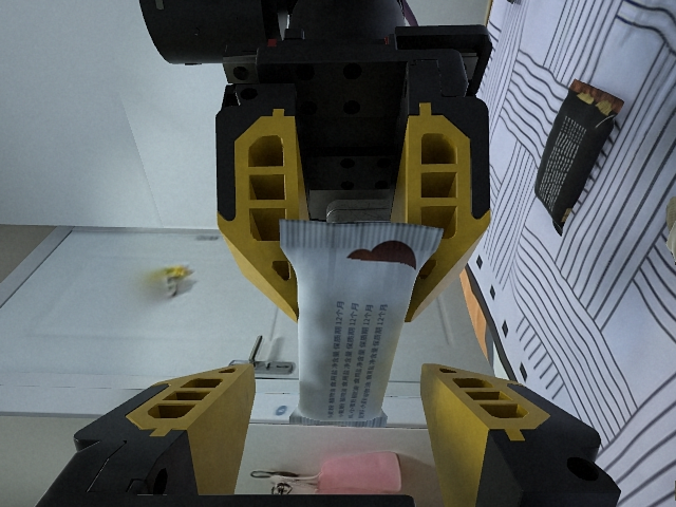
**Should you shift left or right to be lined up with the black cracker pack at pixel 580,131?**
I'd say right.

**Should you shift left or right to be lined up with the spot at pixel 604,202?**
I'd say right.

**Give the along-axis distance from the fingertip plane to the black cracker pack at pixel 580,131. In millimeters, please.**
Roughly 169 mm ahead of the tips.

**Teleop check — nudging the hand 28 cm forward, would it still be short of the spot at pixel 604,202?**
No

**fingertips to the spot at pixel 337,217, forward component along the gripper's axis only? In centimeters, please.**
7 cm or so.

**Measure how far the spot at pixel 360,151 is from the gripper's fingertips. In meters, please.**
The gap is 0.09 m.

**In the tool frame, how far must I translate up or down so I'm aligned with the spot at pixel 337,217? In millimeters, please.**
Move 47 mm up.

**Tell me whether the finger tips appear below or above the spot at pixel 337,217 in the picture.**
The finger tips appear below the spot at pixel 337,217 in the picture.

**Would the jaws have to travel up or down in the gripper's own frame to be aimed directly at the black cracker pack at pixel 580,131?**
Go up.

